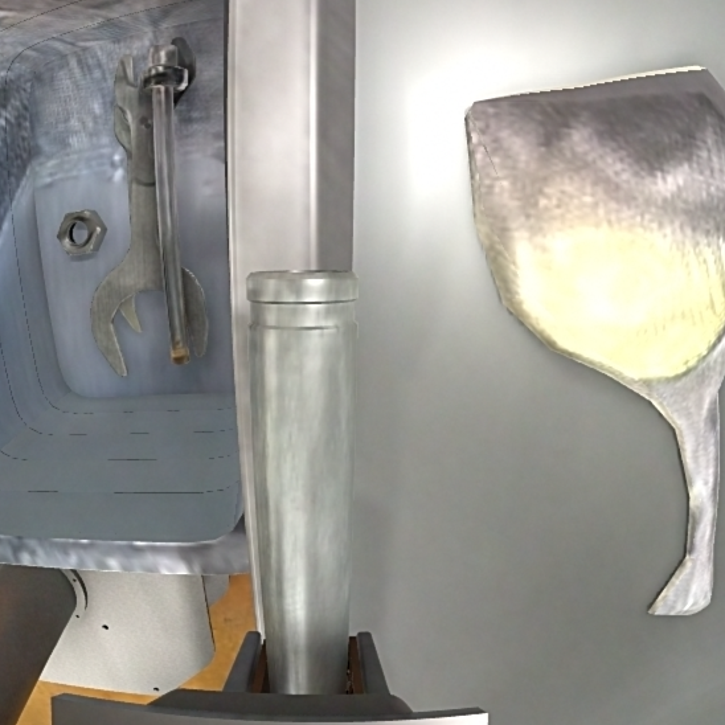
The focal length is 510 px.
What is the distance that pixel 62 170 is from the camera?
46.4cm

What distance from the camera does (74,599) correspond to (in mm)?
698

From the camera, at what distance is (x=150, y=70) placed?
39.6 centimetres

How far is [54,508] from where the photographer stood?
12.41 inches

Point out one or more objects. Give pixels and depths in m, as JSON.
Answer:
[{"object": "grey yellow utensil", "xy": [651, 204], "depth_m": 0.145}, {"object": "metal shaft", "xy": [312, 392], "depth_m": 0.081}]

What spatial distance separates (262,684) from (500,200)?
156 mm

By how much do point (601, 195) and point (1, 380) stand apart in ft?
1.64

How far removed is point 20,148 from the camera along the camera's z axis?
0.43 m

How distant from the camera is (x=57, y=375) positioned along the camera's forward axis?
50.8 centimetres

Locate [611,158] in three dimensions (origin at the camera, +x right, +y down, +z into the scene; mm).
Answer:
(82, -70, 146)

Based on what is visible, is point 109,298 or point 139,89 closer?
point 139,89

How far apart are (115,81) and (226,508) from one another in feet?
1.45

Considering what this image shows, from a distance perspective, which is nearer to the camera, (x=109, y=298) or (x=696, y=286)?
(x=696, y=286)

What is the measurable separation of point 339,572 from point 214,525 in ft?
0.80

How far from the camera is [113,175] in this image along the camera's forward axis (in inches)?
18.62

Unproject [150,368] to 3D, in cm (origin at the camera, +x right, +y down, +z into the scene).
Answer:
(-23.3, 0.2, 52.8)

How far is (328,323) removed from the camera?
8.1cm

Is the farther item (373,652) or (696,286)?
(696,286)
